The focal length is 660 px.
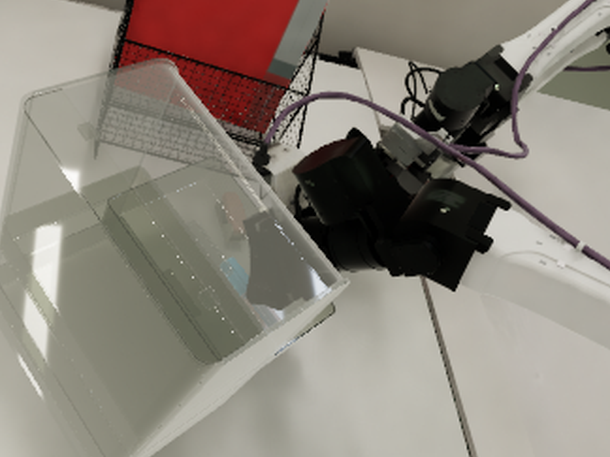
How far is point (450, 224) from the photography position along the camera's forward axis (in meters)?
0.539

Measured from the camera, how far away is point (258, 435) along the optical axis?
769 mm

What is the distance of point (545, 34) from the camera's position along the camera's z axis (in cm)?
86.2

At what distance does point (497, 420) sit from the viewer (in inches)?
36.72

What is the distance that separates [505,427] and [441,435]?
0.104 m

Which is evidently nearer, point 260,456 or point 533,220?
point 260,456

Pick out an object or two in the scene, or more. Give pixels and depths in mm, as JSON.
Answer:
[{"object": "clear container", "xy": [181, 275], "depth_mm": 455}]

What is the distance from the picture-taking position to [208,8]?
2.736 ft

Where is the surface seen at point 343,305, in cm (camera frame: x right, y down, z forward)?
(5.1, 10.4, 92.4)

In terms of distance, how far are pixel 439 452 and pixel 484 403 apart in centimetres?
11.0

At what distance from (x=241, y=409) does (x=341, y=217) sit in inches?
12.05

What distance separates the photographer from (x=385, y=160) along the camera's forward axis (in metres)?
0.846

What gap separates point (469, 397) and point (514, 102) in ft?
1.296

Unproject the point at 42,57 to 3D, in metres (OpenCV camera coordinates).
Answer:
(-0.380, -0.248, 0.917)

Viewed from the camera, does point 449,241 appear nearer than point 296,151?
Yes

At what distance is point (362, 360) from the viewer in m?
0.890

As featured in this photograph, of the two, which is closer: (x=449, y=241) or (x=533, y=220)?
(x=449, y=241)

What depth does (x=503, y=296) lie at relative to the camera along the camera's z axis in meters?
0.554
